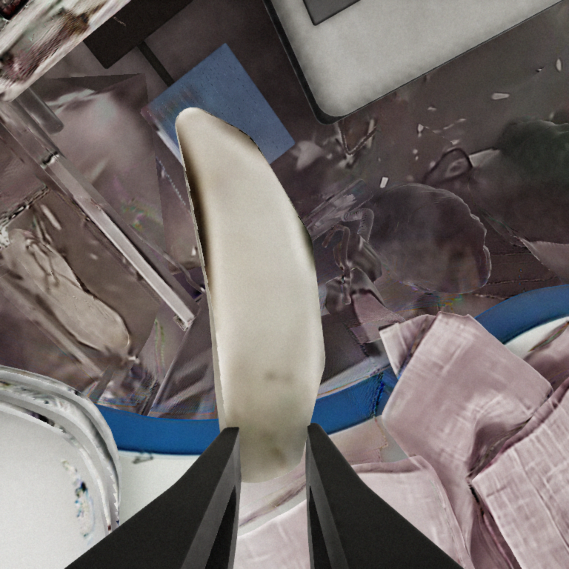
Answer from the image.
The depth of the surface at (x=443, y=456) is 8.7 inches.
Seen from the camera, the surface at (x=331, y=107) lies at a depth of 28.0 inches.
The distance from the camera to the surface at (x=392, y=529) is 2.4 inches.
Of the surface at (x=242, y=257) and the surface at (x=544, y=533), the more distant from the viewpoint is the surface at (x=544, y=533).
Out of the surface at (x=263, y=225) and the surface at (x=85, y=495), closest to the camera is the surface at (x=263, y=225).
